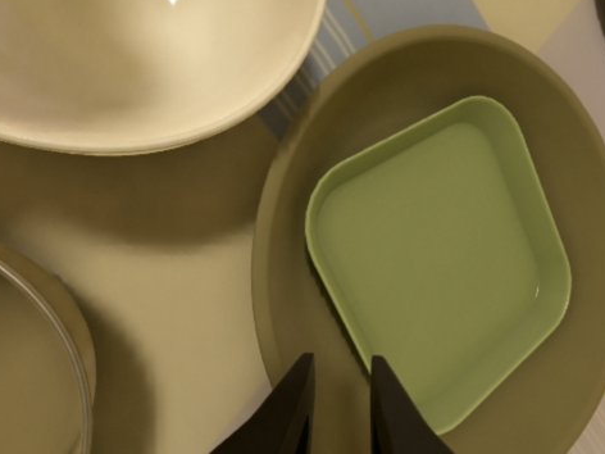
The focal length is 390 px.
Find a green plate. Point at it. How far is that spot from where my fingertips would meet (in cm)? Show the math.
Where the fingertips would meet: pixel (342, 372), depth ≈ 10.5 cm
Green plate: pixel (428, 203), depth ≈ 19.4 cm
Forward = object depth - fingertip depth = 19.4 - 10.5 = 8.9 cm
Right of the fingertips ≈ 4.5 cm
Down from the fingertips ≈ -5.0 cm
Straight-line distance = √(forward² + right² + down²) = √(8.9² + 4.5² + (-5.0)²) = 11.2 cm
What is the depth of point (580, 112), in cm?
20.2
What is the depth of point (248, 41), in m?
0.139
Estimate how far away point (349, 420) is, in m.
0.163
